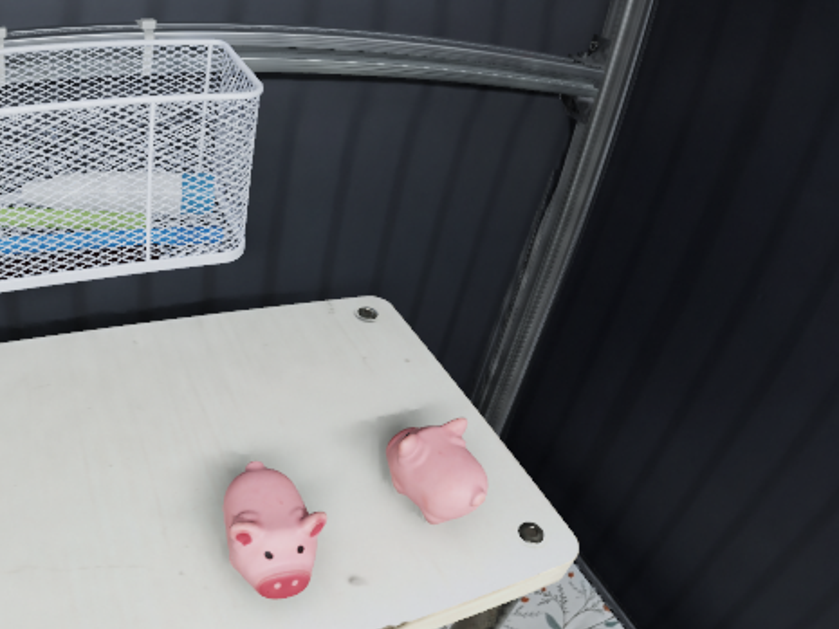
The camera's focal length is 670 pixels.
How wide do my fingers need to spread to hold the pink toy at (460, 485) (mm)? 35 millimetres.
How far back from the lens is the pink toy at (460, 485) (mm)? 247 millimetres.
